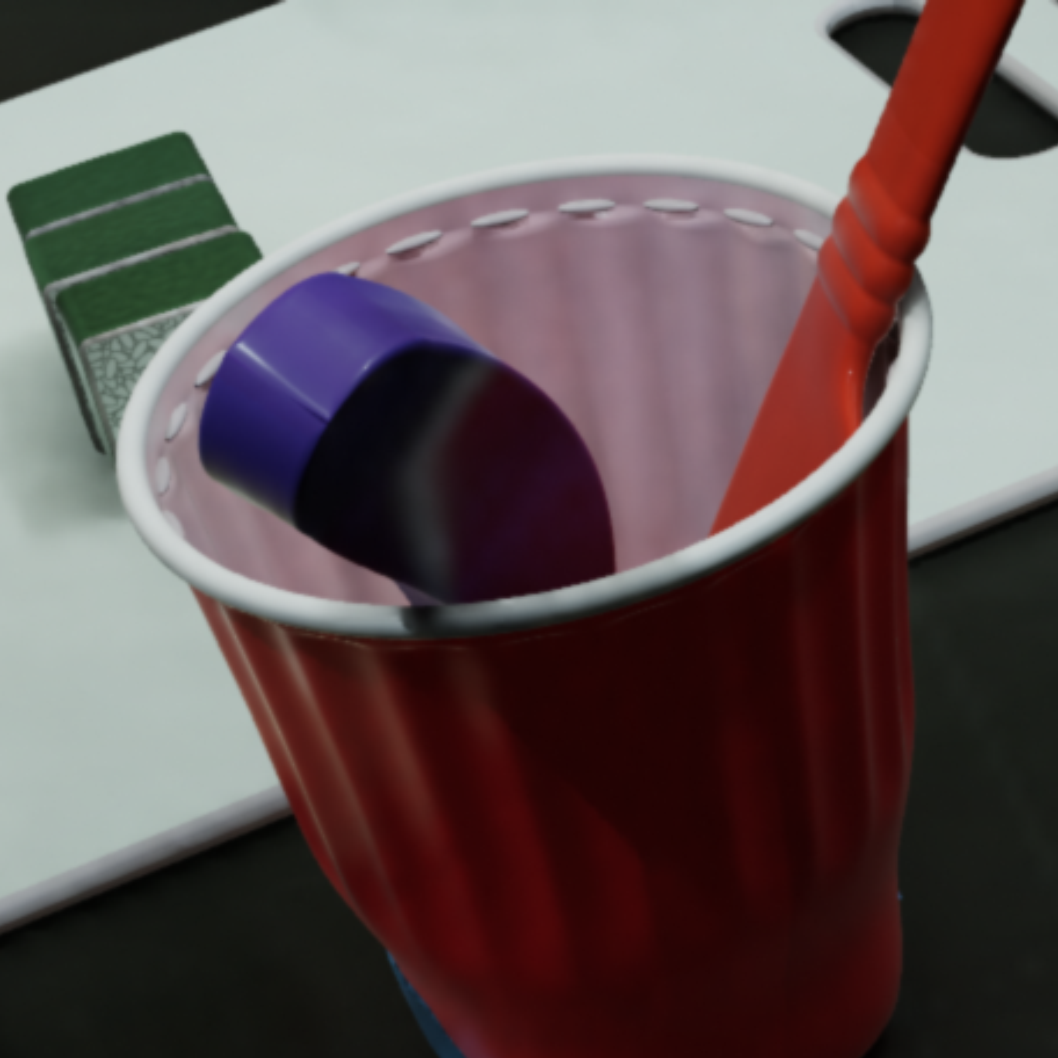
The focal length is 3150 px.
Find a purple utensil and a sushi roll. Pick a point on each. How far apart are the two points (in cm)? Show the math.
Purple utensil: at (490, 451), depth ≈ 32.8 cm
Sushi roll: at (154, 172), depth ≈ 58.8 cm
Gap in the image plane ≈ 8.8 cm
Depth gap = 58.8 - 32.8 = 26.0 cm
Distance = sqrt(gap in the image plane^2 + depth gap^2) = sqrt(8.8^2 + 26.0^2) = 27.4 cm
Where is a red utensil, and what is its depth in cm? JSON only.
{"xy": [799, 414], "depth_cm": 38.3}
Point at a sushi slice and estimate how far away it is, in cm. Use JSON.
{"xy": [133, 233], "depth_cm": 57.0}
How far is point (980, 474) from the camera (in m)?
0.52
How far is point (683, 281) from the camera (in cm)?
41.6
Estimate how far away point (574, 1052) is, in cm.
39.6
